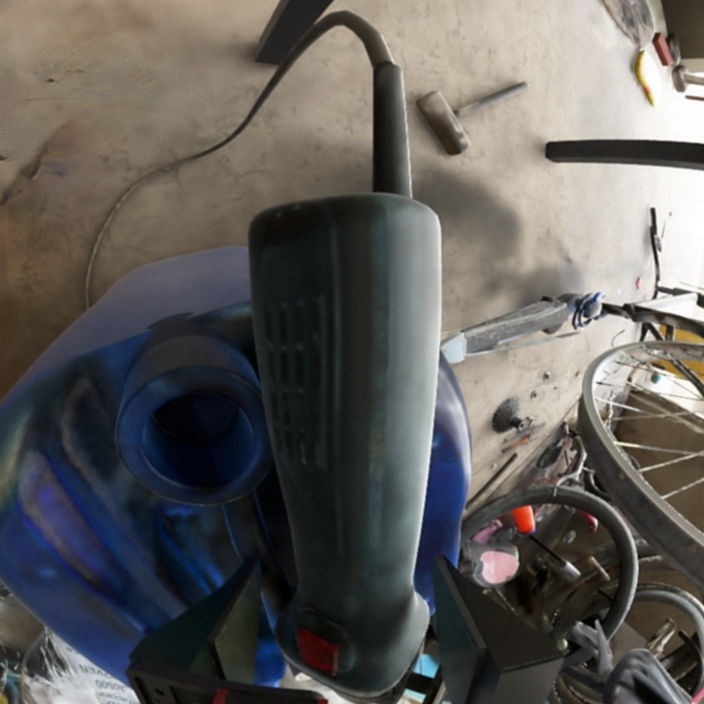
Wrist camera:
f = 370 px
The camera sees the black tyre at [486, 512] at a depth of 98.5 centimeters.
From where the picture was taken, the surface at [106, 307] is about 21.4 centimeters away.
Measured from the camera, the bicycle at [625, 492] is 23.3 centimeters away.
Taking depth into account, the hammer at [435, 108] and the black sprocket cassette at [508, 417] are 73.0 centimeters apart.
